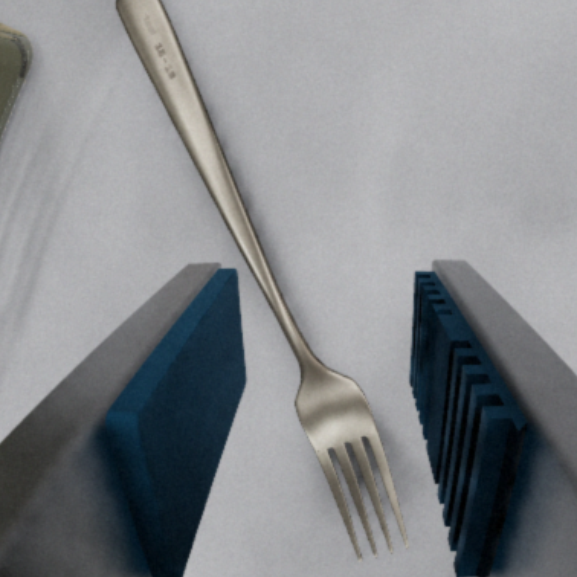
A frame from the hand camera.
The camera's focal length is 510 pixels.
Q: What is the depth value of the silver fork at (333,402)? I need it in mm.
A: 163
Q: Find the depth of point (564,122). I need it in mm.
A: 132
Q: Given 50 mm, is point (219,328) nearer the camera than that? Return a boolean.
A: False
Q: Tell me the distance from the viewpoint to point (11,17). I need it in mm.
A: 135
